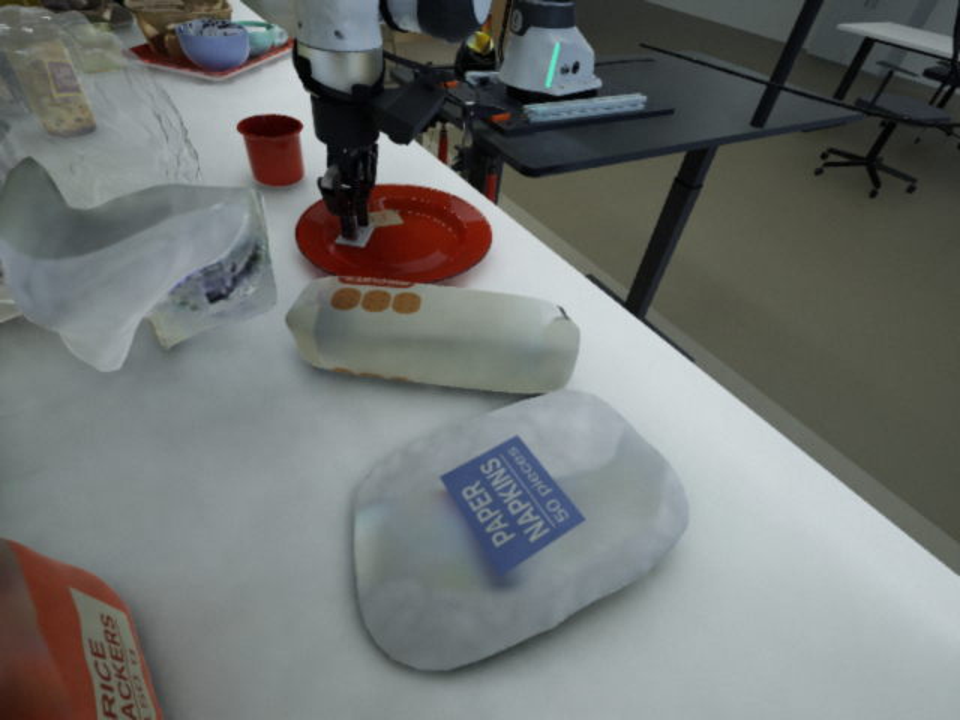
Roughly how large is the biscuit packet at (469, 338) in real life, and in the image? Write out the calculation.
Real span ≈ 27.1 cm
Opposite edges: (285, 317), (578, 351)
Apparent span = √((578 - 285)² + (351 - 317)²) = 295 px
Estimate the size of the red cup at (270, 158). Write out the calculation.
Real span ≈ 11.3 cm
Opposite edges: (269, 114), (272, 185)
Apparent span = √((272 - 269)² + (185 - 114)²) = 71 px
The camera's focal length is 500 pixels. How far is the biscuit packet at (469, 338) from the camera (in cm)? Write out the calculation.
Distance from the camera = focal length × real span / apparent span = 500 × 27.1 / 295 = 45.9 cm
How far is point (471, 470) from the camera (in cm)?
40.3
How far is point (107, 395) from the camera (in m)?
0.456
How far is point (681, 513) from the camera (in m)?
0.376
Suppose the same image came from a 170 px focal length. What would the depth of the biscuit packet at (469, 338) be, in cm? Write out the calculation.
Distance from the camera = focal length × real span / apparent span = 170 × 27.1 / 295 = 15.6 cm
